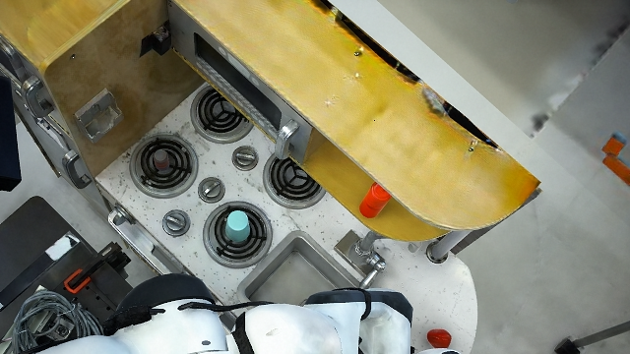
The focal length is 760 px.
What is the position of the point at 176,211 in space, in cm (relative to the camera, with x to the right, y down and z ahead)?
(-26.9, 6.8, 148.5)

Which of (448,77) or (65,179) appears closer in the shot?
(65,179)

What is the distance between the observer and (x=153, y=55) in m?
1.31

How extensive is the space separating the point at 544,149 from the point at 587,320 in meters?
0.50

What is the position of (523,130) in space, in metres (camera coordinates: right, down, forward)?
(0.618, -0.139, 2.268)

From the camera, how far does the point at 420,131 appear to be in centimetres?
114.2

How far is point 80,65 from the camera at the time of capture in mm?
1139

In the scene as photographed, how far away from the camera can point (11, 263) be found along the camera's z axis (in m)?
1.29

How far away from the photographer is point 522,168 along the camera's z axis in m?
1.14

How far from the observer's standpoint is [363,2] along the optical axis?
235.5 centimetres

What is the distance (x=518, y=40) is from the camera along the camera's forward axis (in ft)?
7.78

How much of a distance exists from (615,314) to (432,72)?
2.834 feet

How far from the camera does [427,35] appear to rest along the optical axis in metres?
2.34

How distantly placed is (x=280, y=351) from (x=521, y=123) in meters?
1.65

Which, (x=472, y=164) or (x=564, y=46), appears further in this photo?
(x=564, y=46)

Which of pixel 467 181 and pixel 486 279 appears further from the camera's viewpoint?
pixel 486 279

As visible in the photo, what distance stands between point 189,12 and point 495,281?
4.204ft
